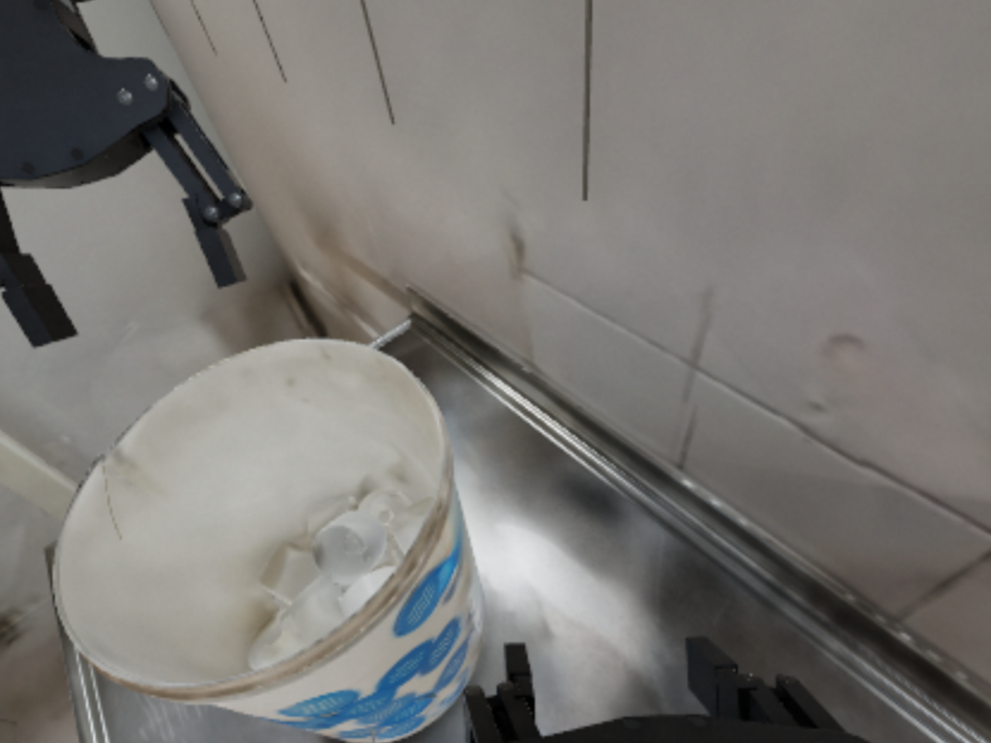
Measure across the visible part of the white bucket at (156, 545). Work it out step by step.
Real size ≈ 25.6 cm
Edges: (81, 480), (477, 571)
Apparent size = √((477 − 81)² + (571 − 480)²) = 406 px
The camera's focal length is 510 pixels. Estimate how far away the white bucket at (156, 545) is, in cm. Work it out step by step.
Depth = focal length × real size / apparent size = 510 × 25.6 / 406 = 32.2 cm
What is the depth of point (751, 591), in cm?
46.0
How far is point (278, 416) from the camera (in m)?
0.410
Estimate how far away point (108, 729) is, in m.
0.469
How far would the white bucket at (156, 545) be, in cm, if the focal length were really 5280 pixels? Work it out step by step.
Depth = focal length × real size / apparent size = 5280 × 25.6 / 406 = 332.9 cm
